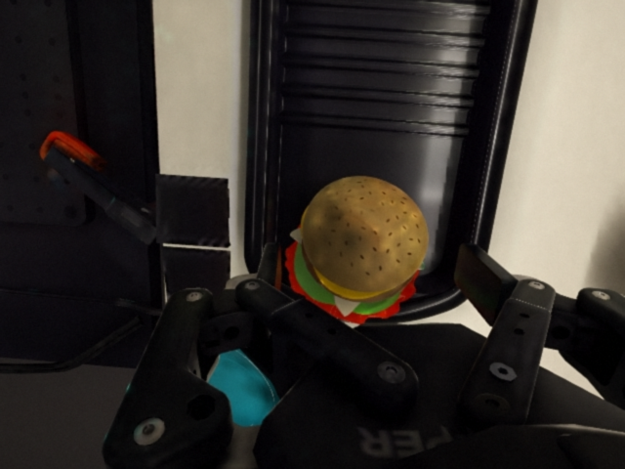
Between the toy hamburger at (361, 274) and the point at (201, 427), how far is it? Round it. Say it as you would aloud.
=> ten centimetres
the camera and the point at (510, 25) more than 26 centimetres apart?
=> no
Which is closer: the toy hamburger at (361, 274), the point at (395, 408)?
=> the point at (395, 408)
